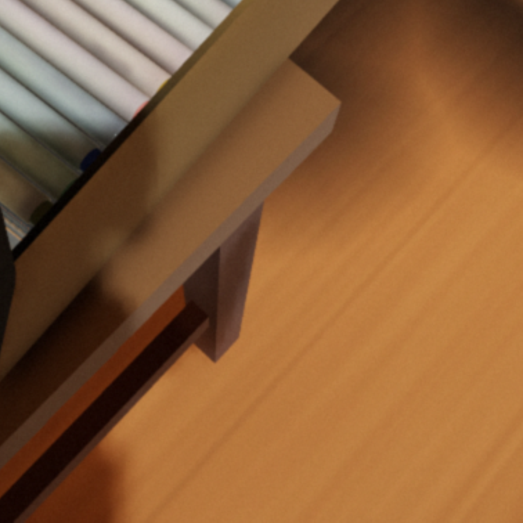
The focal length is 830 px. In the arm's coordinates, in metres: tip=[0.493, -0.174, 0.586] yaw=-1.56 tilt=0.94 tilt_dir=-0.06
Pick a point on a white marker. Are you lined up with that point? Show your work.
White marker: pixel (82, 62)
Where the gripper would land, going straight down: (226, 451)
Error right in the picture ≈ -0.060 m
Error up in the picture ≈ 0.096 m
Picture right, in the arm's axes = (cos(yaw), sin(yaw)) = (cos(-1.56), sin(-1.56)) = (0.011, -1.000)
Picture up, in the arm's axes = (-sin(yaw), cos(yaw)) = (1.000, 0.011)
Move = error right · picture right + error up · picture up = -0.060 · (0.011, -1.000) + 0.096 · (1.000, 0.011) = (0.095, 0.061) m
New position = tip + move = (0.493, -0.174) + (0.095, 0.061) = (0.588, -0.113) m
Length of the move = √(0.095² + 0.061²) = 0.113 m
Lined up (within 0.02 m)? 0.113 ≥ 0.02, so no
